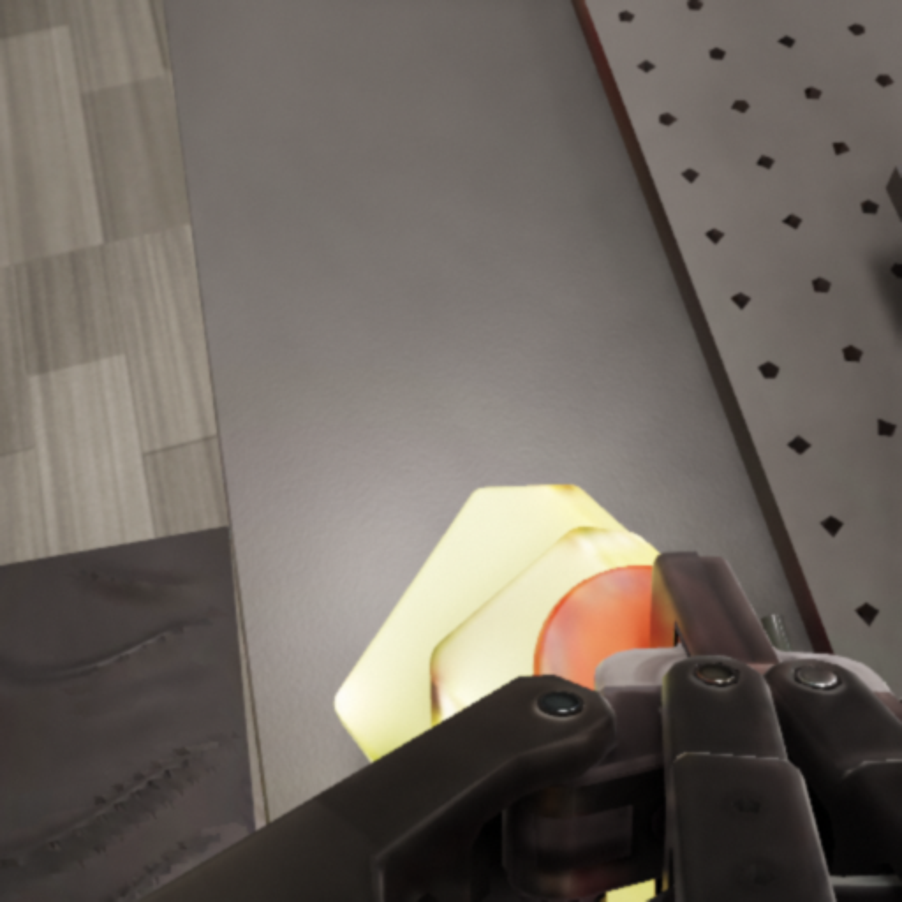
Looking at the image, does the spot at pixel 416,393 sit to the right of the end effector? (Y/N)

N

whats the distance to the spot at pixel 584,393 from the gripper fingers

7 in

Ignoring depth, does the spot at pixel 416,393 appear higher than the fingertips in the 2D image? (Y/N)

Y

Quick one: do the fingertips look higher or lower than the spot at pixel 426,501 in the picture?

lower

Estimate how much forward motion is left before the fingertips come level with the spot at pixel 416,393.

7 in

